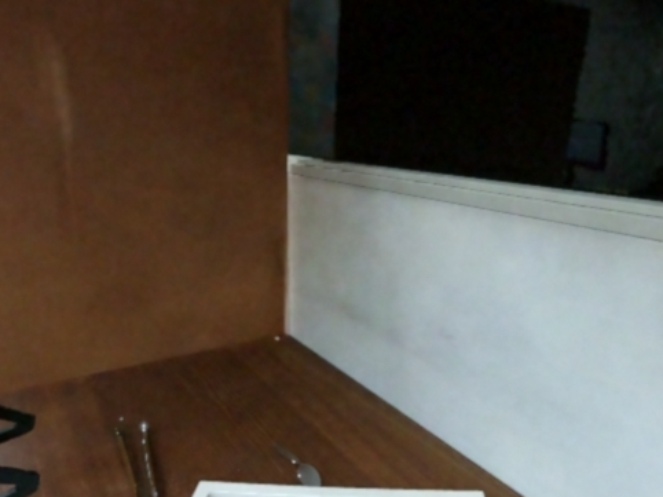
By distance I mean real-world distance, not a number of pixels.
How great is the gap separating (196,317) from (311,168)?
0.379 m

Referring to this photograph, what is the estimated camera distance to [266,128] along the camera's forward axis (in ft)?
3.655

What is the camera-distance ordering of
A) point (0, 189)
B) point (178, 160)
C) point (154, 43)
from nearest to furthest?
point (0, 189), point (154, 43), point (178, 160)

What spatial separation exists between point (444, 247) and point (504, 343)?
0.159 meters

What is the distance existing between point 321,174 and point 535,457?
0.620m

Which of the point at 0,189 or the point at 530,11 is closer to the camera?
the point at 530,11

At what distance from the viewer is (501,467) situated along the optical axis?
2.342 ft

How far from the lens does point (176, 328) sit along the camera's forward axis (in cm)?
111.6

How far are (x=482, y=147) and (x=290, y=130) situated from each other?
57.7 cm

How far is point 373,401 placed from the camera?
3.077 ft

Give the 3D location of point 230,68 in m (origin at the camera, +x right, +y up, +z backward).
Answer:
(-0.182, 0.327, -1.054)

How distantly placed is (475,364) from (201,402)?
0.473 m

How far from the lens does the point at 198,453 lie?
0.789m

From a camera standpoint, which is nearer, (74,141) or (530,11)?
(530,11)

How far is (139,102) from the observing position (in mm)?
993

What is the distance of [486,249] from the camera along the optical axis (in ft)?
2.309

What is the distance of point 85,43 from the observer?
932 millimetres

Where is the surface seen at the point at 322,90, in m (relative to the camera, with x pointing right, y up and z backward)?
(-0.015, 0.307, -1.113)

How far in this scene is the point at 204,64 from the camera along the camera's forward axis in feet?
3.381

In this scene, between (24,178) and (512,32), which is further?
(24,178)

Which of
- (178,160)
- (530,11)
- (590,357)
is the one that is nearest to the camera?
(590,357)

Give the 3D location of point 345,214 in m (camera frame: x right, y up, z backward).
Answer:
(0.027, 0.059, -0.987)

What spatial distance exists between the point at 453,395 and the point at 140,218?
0.639m
